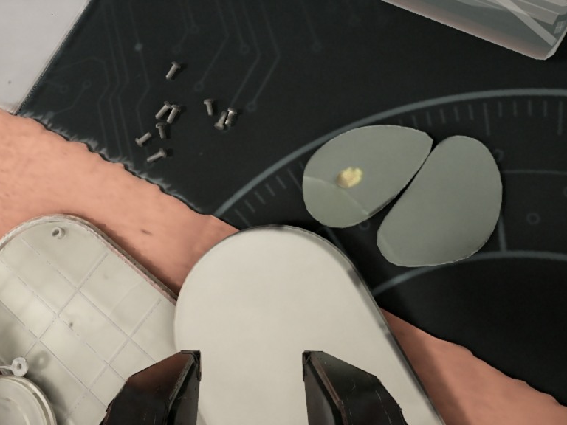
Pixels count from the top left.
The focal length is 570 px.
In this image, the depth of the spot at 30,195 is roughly 20.1 cm.
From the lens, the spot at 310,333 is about 16.4 cm away.
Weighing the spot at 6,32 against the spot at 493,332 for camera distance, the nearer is the spot at 493,332.
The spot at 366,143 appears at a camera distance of 18.5 cm.
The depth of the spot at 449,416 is 16.2 cm.
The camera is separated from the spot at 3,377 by 17.7 cm.
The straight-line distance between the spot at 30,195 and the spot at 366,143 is 12.0 cm.
